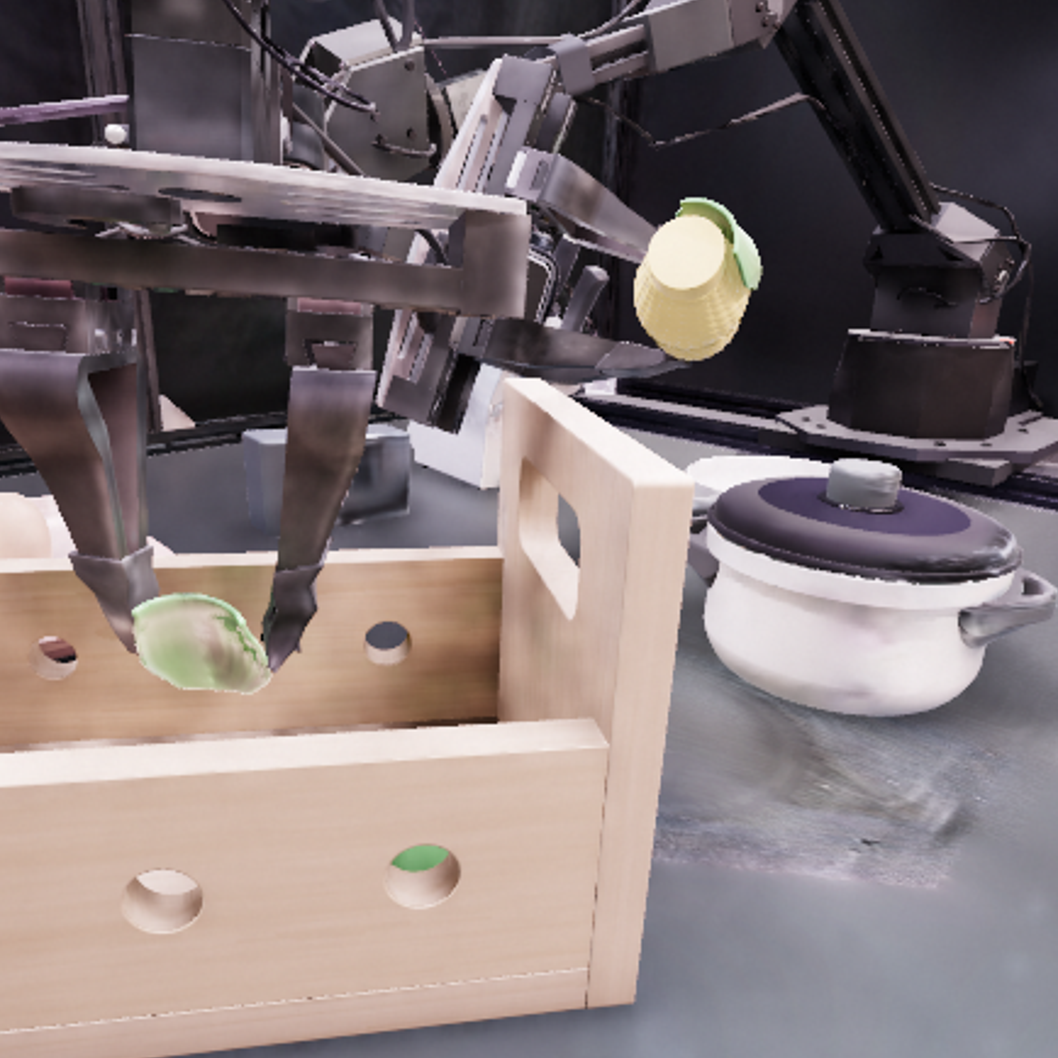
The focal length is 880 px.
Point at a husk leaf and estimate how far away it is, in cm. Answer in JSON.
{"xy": [215, 654], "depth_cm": 23.6}
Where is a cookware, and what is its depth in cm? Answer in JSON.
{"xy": [869, 520], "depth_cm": 33.5}
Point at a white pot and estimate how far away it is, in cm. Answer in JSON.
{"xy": [764, 630], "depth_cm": 34.1}
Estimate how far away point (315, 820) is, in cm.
17.4
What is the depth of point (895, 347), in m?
0.675
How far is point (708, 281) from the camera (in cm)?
27.7
